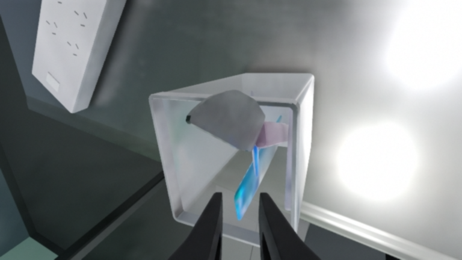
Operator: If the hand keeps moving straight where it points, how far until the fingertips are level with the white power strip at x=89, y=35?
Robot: Approximately 7.9 in.
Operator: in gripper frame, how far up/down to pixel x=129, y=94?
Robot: Down by 1.8 in.
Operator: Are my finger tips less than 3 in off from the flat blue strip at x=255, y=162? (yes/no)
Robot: Yes.
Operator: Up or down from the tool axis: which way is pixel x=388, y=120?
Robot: Down.
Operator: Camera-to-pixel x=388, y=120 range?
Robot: Approximately 8.1 in.
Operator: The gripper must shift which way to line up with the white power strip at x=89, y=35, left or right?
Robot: Left.
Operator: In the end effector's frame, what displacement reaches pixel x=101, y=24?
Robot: Left by 5.4 in, up by 1.5 in, forward by 7.8 in.
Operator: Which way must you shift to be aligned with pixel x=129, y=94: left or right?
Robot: Left.
